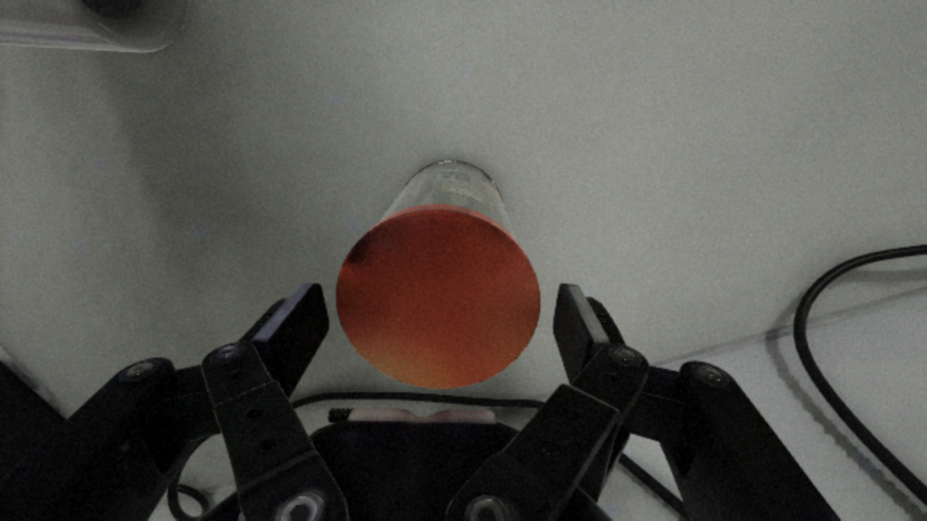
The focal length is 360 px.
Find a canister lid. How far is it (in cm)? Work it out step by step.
Pixel: (404, 301)
Edges: (370, 230), (508, 367)
Size in pixels = sqrt((508 - 370)^2 + (367 - 230)^2) = 194 px
Actual size ≈ 7.6 cm
Distance from the camera = focal length * actual size / size in pixels = 360 * 7.6 / 194 = 14.1 cm
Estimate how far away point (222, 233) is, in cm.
26.7
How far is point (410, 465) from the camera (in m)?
0.067
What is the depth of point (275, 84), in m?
0.228
